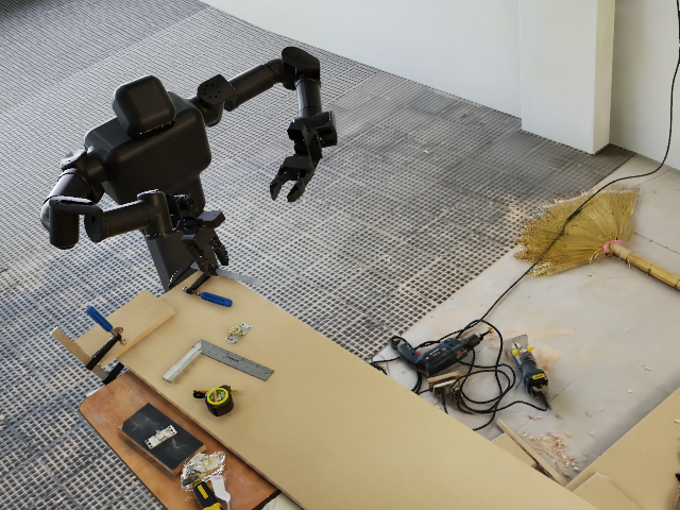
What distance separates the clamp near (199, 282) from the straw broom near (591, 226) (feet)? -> Somewhere around 6.0 ft.
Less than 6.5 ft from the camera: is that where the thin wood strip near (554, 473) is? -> no
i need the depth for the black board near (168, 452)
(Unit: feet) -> Close to 7.9 ft.
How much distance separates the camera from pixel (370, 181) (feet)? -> It's about 15.1 ft away.
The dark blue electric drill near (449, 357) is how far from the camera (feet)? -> Roughly 11.5 ft.
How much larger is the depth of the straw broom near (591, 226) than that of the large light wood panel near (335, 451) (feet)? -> Roughly 5.4 ft farther from the camera.
